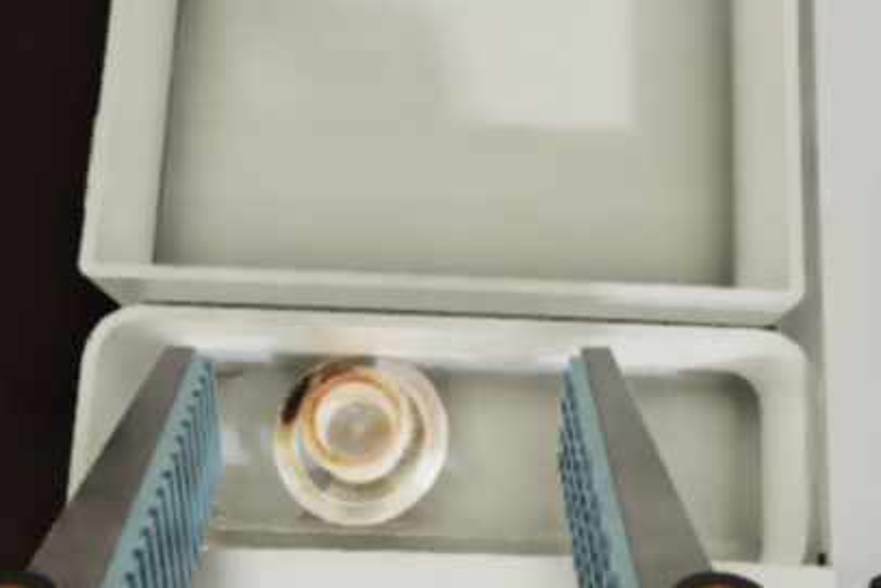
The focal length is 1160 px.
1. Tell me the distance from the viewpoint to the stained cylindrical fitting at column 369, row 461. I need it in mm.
roughly 193 mm
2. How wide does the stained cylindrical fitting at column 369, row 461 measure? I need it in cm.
roughly 3.2 cm
